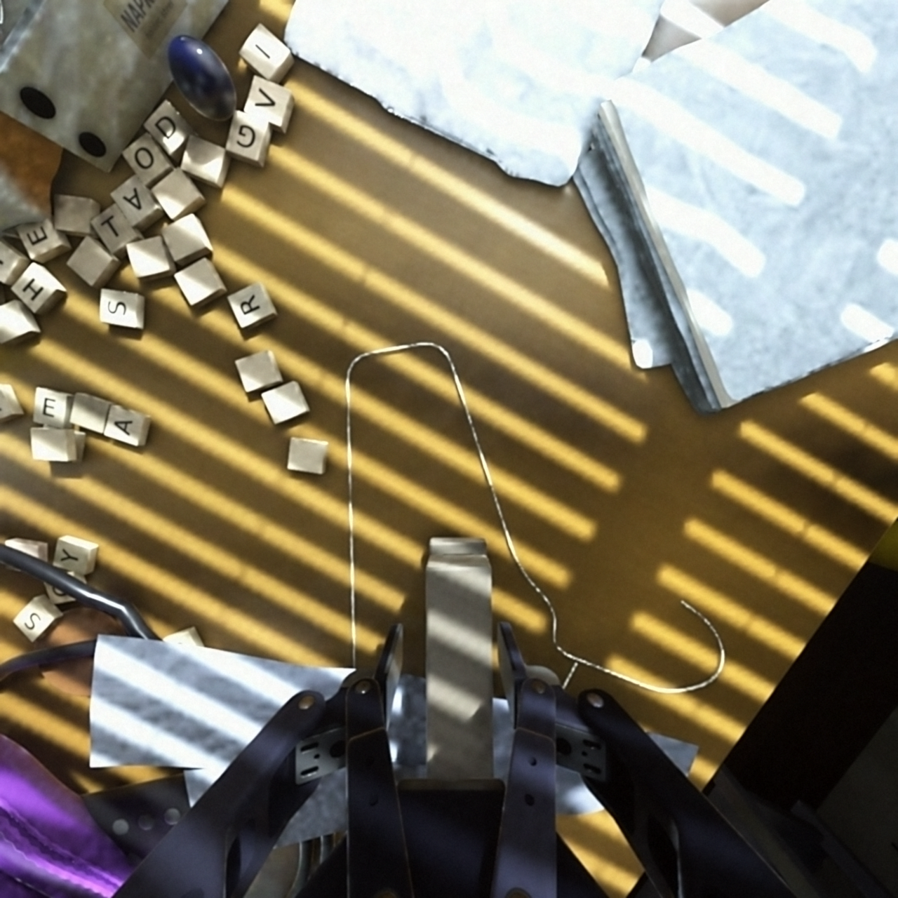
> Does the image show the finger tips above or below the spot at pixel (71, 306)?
The finger tips appear below the spot at pixel (71, 306) in the image.
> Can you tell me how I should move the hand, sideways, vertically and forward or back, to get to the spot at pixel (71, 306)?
Approximately 21.7 centimeters to the left, 18.5 centimeters up and 0.6 centimeters forward.
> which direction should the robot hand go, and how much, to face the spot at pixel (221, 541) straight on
Translate 14.0 centimeters to the left and 4.7 centimeters up.
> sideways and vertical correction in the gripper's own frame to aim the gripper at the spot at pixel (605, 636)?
The alignment correction needed for the spot at pixel (605, 636) in the end effector's frame is 9.5 centimeters to the right and 1.1 centimeters down.
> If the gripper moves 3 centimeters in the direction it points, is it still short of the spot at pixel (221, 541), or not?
No.
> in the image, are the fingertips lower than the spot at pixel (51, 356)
Yes.
